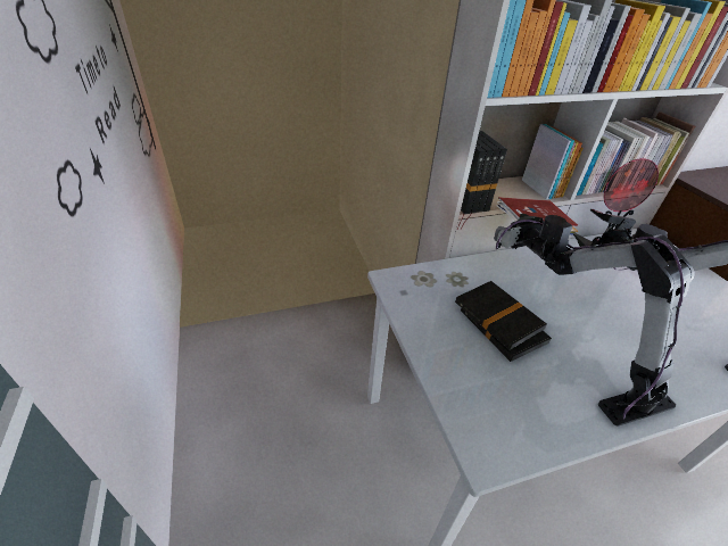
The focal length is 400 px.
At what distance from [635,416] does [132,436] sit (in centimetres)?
141.8

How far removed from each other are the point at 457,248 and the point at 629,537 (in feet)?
4.08

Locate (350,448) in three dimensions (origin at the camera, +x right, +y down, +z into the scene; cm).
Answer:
(-5.5, 74.0, 169.7)

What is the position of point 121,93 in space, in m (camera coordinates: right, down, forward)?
(-1.042, -0.769, 1.729)

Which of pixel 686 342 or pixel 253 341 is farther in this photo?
pixel 253 341

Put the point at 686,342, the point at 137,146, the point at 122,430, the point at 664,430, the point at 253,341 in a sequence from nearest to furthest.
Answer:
the point at 664,430 → the point at 122,430 → the point at 686,342 → the point at 137,146 → the point at 253,341

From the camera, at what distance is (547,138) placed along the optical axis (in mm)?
1459

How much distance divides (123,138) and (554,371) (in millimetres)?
1813

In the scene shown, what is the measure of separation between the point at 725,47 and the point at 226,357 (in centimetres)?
229.7

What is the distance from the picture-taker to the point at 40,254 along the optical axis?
0.86 metres

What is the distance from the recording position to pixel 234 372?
195.8 centimetres

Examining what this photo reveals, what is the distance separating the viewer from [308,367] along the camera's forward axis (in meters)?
2.00

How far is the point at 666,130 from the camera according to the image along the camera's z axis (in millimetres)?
1522

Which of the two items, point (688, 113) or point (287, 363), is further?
point (287, 363)

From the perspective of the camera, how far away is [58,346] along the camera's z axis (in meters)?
0.88

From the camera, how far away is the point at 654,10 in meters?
1.15

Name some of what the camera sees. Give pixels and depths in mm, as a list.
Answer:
- book (495, 311): 1244 mm
- fan screen (645, 172): 1458 mm

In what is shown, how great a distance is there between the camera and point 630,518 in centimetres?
154.4
